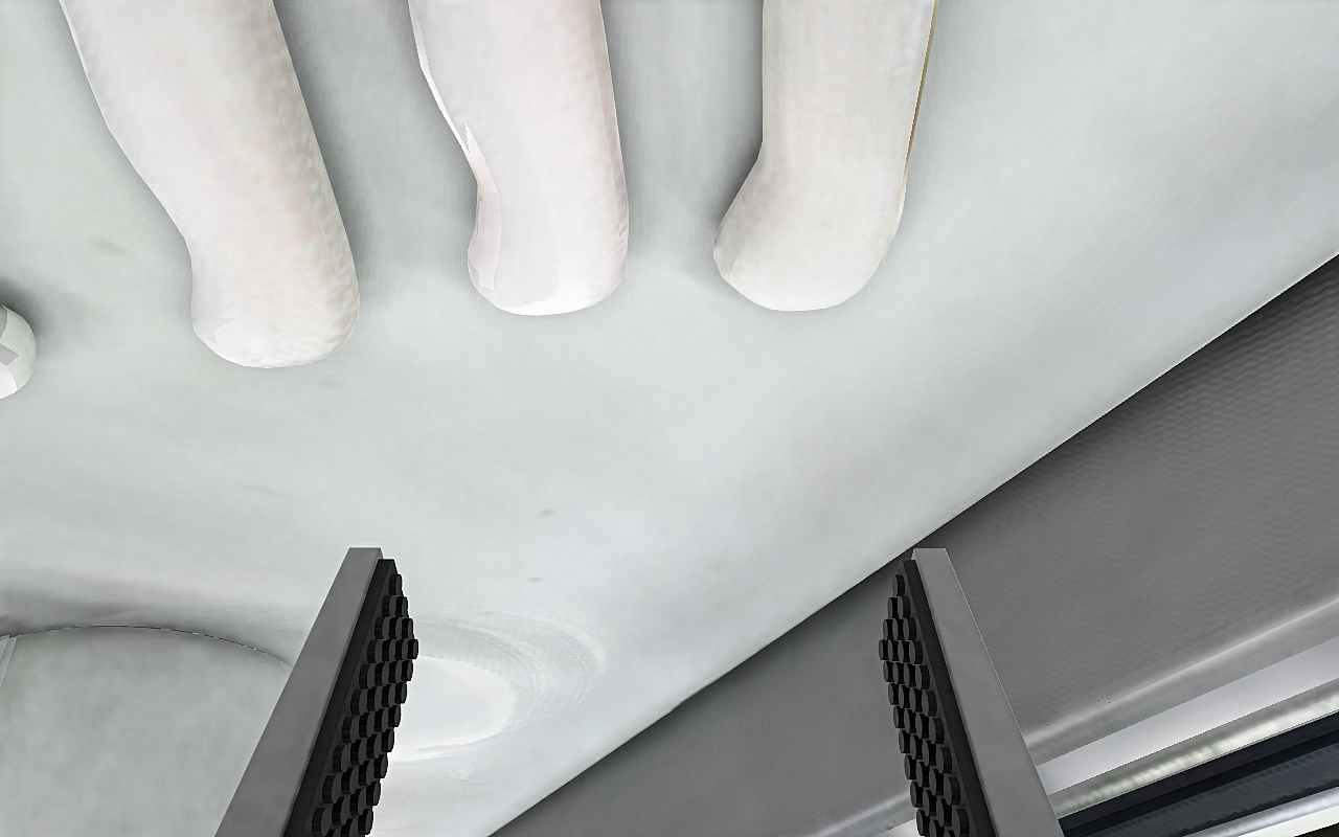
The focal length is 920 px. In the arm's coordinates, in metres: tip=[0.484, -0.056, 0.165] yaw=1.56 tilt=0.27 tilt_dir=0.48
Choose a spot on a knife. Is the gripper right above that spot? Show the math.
Knife: pixel (827, 234)
Going straight down, the gripper lands at: (609, 270)
Offset right in the picture ≈ 0.045 m
Offset up in the picture ≈ 0.004 m
Picture right, in the arm's axes = (cos(yaw), sin(yaw)) = (cos(1.56), sin(1.56)) = (0.011, 1.000)
Picture up, in the arm's axes = (-sin(yaw), cos(yaw)) = (-1.000, 0.011)
Move = offset right * picture right + offset up * picture up = 0.045 * (0.011, 1.000) + 0.004 * (-1.000, 0.011) = (-0.004, 0.045) m
New position = tip + move = (0.484, -0.056) + (-0.004, 0.045) = (0.480, -0.011) m
Length of the move = sqrt((-0.004)^2 + 0.045^2) = 0.045 m
Lined up (within 0.02 m)? 0.045 >= 0.02, so no
